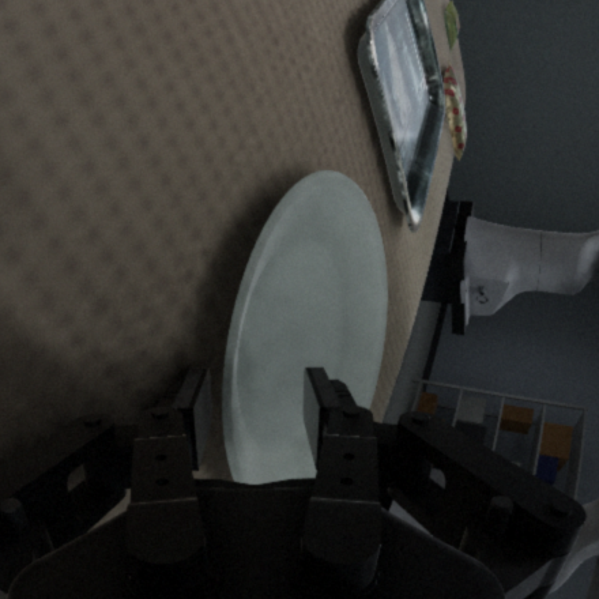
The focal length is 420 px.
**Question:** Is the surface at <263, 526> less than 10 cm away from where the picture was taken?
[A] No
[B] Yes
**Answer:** B

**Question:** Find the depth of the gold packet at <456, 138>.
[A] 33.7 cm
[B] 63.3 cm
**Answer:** B

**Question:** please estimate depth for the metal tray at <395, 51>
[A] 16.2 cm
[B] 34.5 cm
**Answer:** B

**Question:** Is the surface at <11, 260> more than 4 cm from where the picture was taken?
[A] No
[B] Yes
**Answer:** B

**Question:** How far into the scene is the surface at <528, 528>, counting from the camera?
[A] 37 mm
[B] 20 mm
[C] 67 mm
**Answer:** C

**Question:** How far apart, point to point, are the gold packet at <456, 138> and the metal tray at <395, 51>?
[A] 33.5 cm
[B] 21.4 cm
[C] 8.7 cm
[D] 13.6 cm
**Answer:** A

